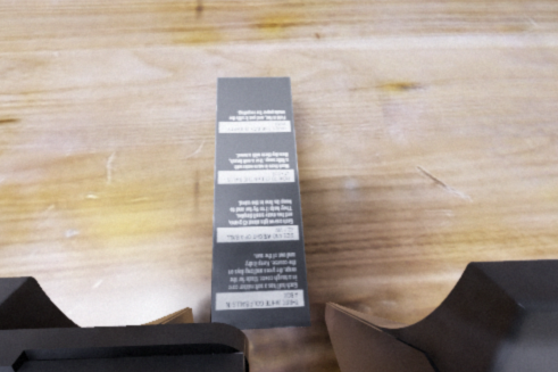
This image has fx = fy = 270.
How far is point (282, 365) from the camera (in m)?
0.146
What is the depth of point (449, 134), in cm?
19.6
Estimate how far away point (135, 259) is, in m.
0.161
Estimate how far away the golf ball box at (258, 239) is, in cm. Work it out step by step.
Real size ≈ 12.7 cm
Edges: (255, 77), (260, 328)
Apparent size = √((260 - 255)² + (328 - 77)²) = 251 px
Distance = focal length × real size / apparent size = 270 × 12.7 / 251 = 13.7 cm
